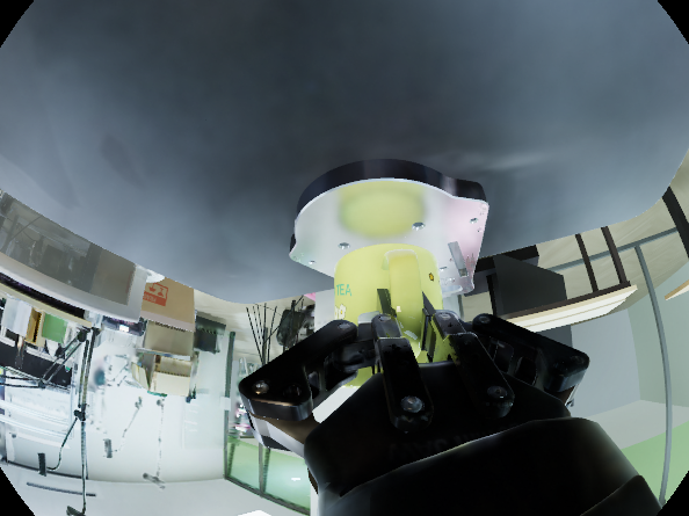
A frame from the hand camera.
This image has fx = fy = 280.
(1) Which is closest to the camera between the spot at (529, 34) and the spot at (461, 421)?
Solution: The spot at (461, 421).
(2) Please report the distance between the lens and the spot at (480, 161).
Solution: 176mm.
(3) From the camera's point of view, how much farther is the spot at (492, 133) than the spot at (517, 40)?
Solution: 61mm.
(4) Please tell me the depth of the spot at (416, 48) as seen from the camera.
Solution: 107mm.
